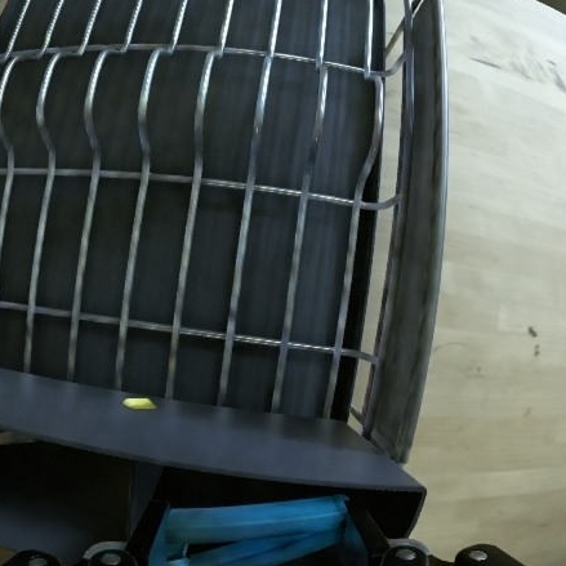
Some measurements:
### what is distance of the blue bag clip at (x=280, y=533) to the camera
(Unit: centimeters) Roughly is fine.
11cm

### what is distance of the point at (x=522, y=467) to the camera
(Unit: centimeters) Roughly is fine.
30cm

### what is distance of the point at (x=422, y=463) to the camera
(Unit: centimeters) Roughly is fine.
29cm

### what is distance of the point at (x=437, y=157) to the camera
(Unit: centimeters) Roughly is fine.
17cm

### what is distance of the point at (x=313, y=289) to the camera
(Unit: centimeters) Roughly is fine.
25cm

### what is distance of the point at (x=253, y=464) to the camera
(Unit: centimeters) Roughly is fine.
13cm

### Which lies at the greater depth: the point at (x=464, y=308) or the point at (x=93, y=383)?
the point at (x=464, y=308)

